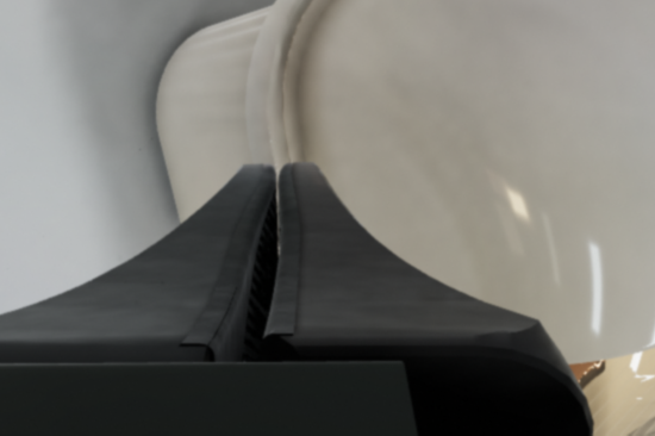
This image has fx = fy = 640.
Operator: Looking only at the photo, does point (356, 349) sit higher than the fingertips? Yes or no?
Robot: No.
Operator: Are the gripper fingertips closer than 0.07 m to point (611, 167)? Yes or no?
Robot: No
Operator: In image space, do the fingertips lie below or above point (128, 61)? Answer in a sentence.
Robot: The fingertips appear below point (128, 61) in the image.
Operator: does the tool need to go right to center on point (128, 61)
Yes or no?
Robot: No
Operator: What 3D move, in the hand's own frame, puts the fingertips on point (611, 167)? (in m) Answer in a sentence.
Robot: Move the gripper 0.093 m to the right, 0.023 m down and 0.063 m forward.
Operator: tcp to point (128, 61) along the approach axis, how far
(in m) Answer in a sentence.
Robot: Point (128, 61) is 0.230 m ahead.
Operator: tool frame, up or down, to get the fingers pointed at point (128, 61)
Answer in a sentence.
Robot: Move down.
